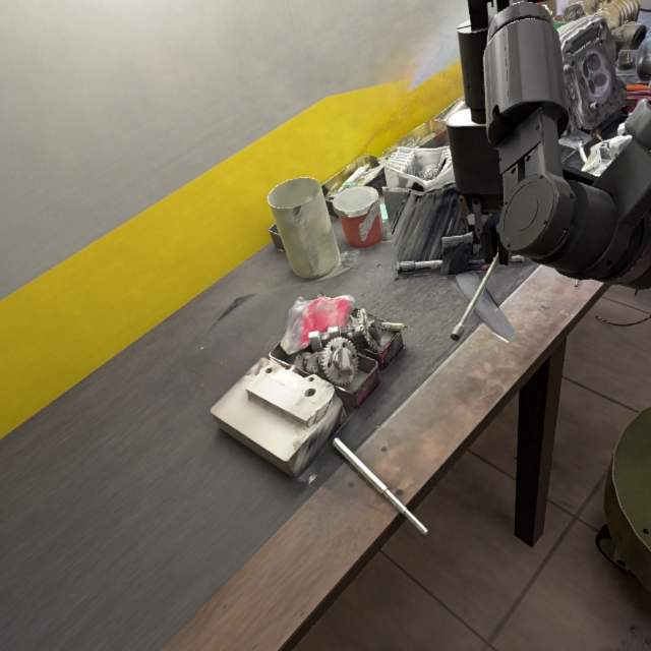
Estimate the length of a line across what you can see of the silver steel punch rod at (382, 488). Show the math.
Actual size ≈ 17.2 cm
Edge pixels: (333, 440), (427, 533)
Size in pixels = √((427 - 333)² + (533 - 440)²) = 132 px
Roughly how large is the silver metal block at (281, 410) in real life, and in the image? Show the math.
Actual size ≈ 13.6 cm
Edge pixels: (249, 448), (314, 374)
Size in pixels = √((314 - 249)² + (448 - 374)²) = 98 px
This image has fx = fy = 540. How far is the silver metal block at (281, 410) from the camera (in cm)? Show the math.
Distance from the camera = focal length × actual size / size in pixels = 540 × 13.6 / 98 = 74.9 cm
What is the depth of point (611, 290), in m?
2.16
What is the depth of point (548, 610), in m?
1.43
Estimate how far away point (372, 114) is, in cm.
117.5
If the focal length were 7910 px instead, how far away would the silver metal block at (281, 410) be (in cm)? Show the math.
Distance from the camera = focal length × actual size / size in pixels = 7910 × 13.6 / 98 = 1097.7 cm
